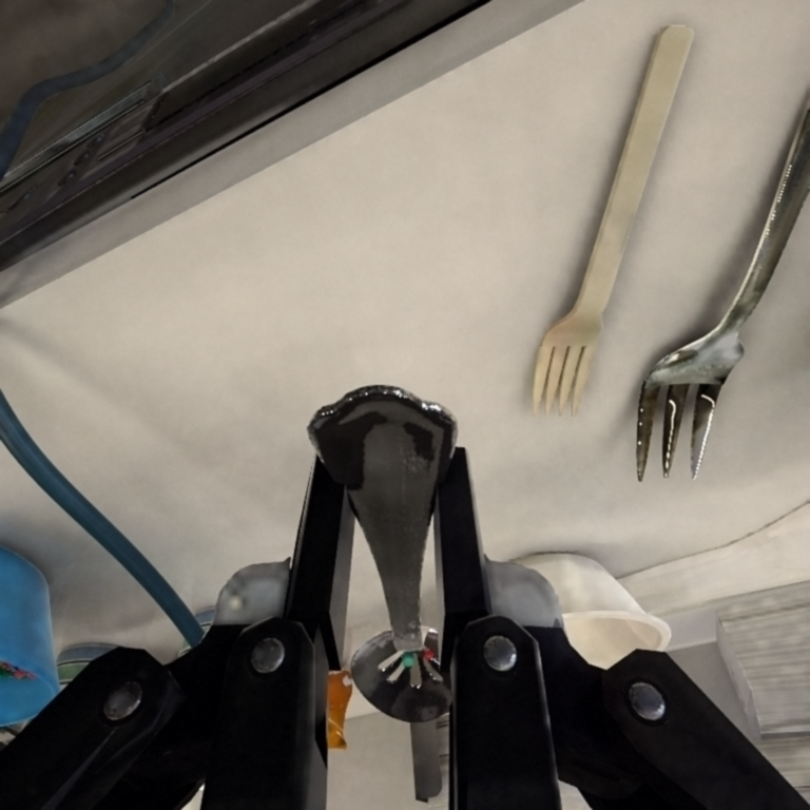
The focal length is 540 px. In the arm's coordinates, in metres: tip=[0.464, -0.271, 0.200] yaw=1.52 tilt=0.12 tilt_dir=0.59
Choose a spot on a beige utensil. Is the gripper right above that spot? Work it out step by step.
Beige utensil: pixel (666, 68)
Where the gripper would land: (374, 228)
Offset right in the picture ≈ 0.086 m
Offset up in the picture ≈ 0.047 m
Picture right, in the arm's axes = (cos(yaw), sin(yaw)) = (cos(1.52), sin(1.52)) = (0.051, 0.999)
Picture up, in the arm's axes = (-sin(yaw), cos(yaw)) = (-0.999, 0.051)
Move = offset right · picture right + offset up · picture up = 0.086 · (0.051, 0.999) + 0.047 · (-0.999, 0.051) = (-0.043, 0.088) m
Target = tip + move = (0.464, -0.271) + (-0.043, 0.088) = (0.421, -0.183) m
Length of the move = √((-0.043)² + 0.088²) = 0.098 m
Lined up (within 0.02 m)? 0.098 ≥ 0.02, so no
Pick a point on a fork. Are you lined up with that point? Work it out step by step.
Fork: pixel (713, 360)
Where the gripper would land: (374, 228)
Offset right in the picture ≈ 0.149 m
Offset up in the picture ≈ -0.069 m
Picture right, in the arm's axes = (cos(yaw), sin(yaw)) = (cos(1.52), sin(1.52)) = (0.051, 0.999)
Picture up, in the arm's axes = (-sin(yaw), cos(yaw)) = (-0.999, 0.051)
Move = offset right · picture right + offset up · picture up = 0.149 · (0.051, 0.999) + (-0.069) · (-0.999, 0.051) = (0.077, 0.145) m
Target = tip + move = (0.464, -0.271) + (0.077, 0.145) = (0.541, -0.126) m
Length of the move = √(0.077² + 0.145²) = 0.164 m
Lined up (within 0.02 m)? 0.164 ≥ 0.02, so no
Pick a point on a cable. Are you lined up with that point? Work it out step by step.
Cable: pixel (189, 630)
Where the gripper would land: (374, 228)
Offset right in the picture ≈ -0.093 m
Offset up in the picture ≈ -0.154 m
Picture right, in the arm's axes = (cos(yaw), sin(yaw)) = (cos(1.52), sin(1.52)) = (0.051, 0.999)
Picture up, in the arm's axes = (-sin(yaw), cos(yaw)) = (-0.999, 0.051)
Move = offset right · picture right + offset up · picture up = -0.093 · (0.051, 0.999) + (-0.154) · (-0.999, 0.051) = (0.149, -0.101) m
Target = tip + move = (0.464, -0.271) + (0.149, -0.101) = (0.613, -0.372) m
Length of the move = √(0.149² + (-0.101)²) = 0.180 m
Lined up (within 0.02 m)? 0.180 ≥ 0.02, so no
